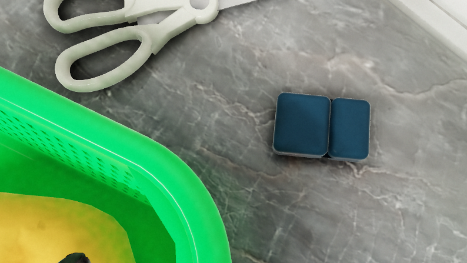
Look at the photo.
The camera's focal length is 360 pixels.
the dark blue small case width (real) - 4 cm
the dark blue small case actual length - 6 cm
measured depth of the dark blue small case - 23 cm
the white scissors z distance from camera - 26 cm
